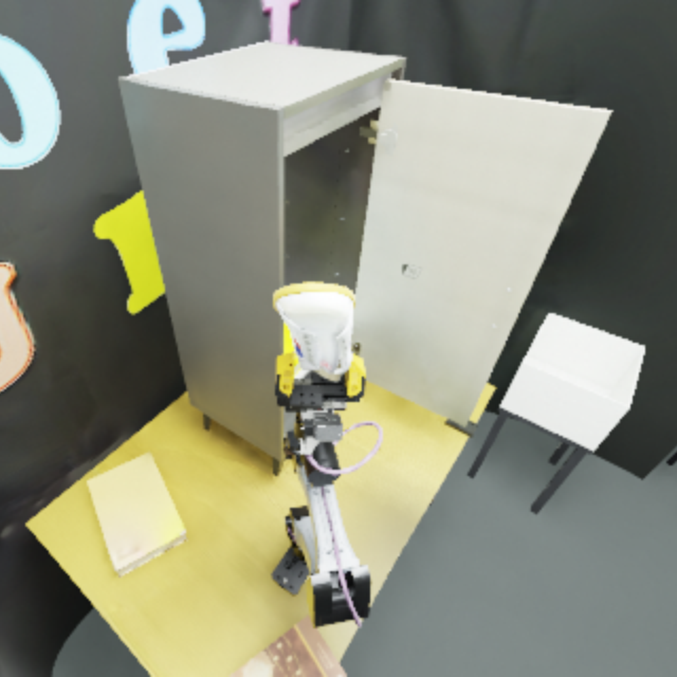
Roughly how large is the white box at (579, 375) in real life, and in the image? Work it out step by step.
Real size ≈ 42.3 cm
Endpoints: (553, 431), (600, 331)
Apparent size = √((600 − 553)² + (431 − 331)²) = 110 px
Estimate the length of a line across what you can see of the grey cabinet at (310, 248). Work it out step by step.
Real size ≈ 78.2 cm
Endpoints: (162, 282), (575, 190)
Apparent size = √((575 − 162)² + (282 − 190)²) = 423 px
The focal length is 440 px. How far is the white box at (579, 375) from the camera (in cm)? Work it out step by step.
Depth = focal length × real size / apparent size = 440 × 42.3 / 110 = 169.2 cm
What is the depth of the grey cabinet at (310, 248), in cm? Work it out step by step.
Depth = focal length × real size / apparent size = 440 × 78.2 / 423 = 81.3 cm
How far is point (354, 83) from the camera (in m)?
0.70
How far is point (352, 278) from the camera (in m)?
1.15
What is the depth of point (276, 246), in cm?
70.9
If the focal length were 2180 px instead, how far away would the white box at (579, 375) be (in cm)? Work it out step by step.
Depth = focal length × real size / apparent size = 2180 × 42.3 / 110 = 838.3 cm
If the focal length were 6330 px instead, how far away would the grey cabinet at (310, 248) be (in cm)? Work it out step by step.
Depth = focal length × real size / apparent size = 6330 × 78.2 / 423 = 1170.2 cm
